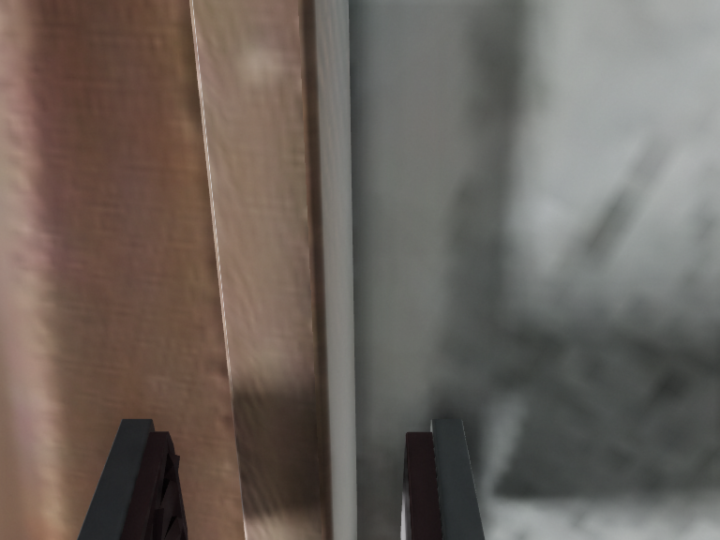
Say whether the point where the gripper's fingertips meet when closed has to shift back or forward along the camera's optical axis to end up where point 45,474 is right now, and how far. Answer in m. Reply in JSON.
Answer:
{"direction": "forward", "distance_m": 0.019}

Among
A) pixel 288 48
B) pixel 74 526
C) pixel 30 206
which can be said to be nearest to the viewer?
pixel 288 48

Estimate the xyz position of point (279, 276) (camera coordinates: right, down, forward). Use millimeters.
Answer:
(-8, 1, 87)

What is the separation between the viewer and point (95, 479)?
0.390 ft

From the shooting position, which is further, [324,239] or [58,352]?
[58,352]

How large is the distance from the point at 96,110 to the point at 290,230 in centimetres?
2.6

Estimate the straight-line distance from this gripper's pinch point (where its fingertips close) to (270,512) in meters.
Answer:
0.006

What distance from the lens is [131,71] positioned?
0.088m

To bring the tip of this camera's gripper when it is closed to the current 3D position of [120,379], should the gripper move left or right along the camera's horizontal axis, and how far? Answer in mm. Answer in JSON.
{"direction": "left", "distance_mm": 23}

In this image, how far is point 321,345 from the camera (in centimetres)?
9.1

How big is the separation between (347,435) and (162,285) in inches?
1.18

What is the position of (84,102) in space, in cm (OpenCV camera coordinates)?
(-3.0, -1.8, 9.1)

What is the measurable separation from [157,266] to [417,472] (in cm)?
3.8

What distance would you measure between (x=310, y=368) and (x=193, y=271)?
0.061ft

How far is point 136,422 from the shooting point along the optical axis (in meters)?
0.096

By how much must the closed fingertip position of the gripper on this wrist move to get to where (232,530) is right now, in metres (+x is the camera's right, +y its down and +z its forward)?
(-0.010, 0.011, 0.016)

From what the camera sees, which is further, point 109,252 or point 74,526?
point 74,526

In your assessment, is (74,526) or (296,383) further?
(74,526)

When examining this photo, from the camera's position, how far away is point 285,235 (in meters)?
0.085

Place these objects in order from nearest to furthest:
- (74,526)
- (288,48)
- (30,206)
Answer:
(288,48), (30,206), (74,526)

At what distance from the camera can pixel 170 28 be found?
0.085 m

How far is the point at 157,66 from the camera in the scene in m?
0.087

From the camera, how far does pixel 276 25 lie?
0.075 meters

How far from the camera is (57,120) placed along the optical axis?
0.303 feet

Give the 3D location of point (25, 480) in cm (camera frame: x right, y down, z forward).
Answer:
(-4.9, 3.1, 12.2)

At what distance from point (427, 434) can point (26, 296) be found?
0.053m
